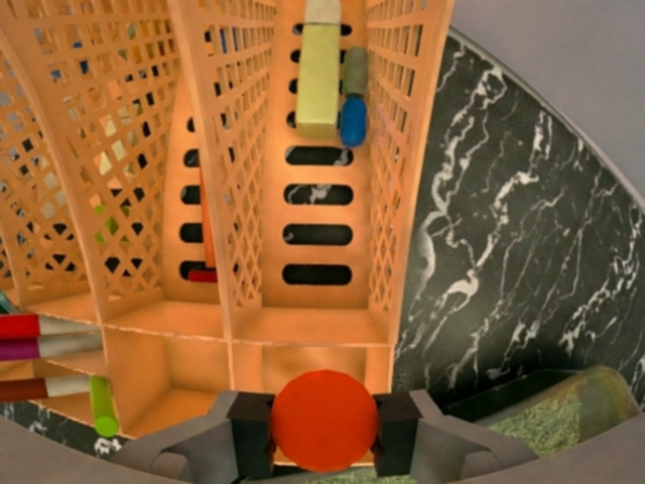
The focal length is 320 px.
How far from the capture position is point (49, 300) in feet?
0.55

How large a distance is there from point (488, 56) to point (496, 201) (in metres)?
0.13

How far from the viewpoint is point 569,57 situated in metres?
0.18

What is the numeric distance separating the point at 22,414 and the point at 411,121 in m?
0.48

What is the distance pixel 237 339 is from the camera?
0.464 feet

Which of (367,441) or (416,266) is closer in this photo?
(367,441)

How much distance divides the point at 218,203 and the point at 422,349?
0.18 meters

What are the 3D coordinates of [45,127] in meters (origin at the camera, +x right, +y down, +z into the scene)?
(-0.116, -0.048, 0.093)

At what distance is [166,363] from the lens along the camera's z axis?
0.21 metres

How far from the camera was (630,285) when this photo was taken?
222 mm

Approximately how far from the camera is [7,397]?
11.5 centimetres

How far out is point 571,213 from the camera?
222 millimetres

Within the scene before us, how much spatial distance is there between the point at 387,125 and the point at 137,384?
0.21 metres

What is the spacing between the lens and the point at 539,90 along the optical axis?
0.809 feet

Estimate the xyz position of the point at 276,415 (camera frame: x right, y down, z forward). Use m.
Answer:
(-0.011, 0.041, 0.067)

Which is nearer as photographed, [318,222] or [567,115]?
[318,222]
